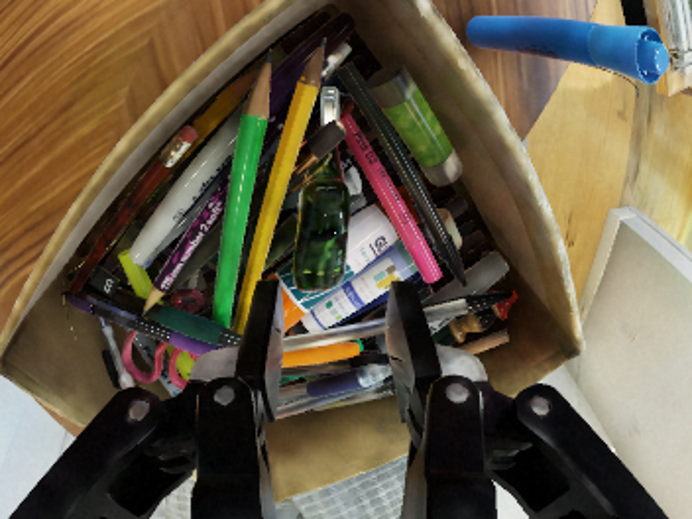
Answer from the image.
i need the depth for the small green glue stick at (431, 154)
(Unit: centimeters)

15 centimeters

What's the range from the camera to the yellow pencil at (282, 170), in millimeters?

123 millimeters

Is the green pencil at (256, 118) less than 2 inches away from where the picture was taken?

no

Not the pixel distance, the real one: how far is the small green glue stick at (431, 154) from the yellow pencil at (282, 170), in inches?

3 inches

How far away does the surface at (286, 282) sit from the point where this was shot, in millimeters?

176 millimeters

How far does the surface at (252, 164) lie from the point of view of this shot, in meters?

0.12 meters

